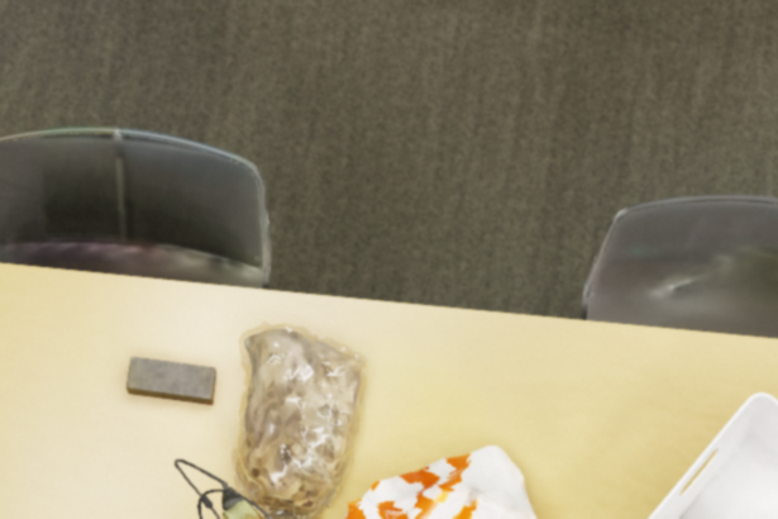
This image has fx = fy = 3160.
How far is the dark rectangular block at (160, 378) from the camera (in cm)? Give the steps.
Physical span ≈ 12.7 cm
Edge pixels: (128, 374), (214, 386)
Apparent span = √((214 − 128)² + (386 − 374)²) = 87 px
Depth = focal length × physical span ÷ apparent span = 3160 × 12.7 ÷ 87 = 461.3 cm
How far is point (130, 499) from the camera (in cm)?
453.4
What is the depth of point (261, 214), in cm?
456.8
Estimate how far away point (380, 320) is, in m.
4.619
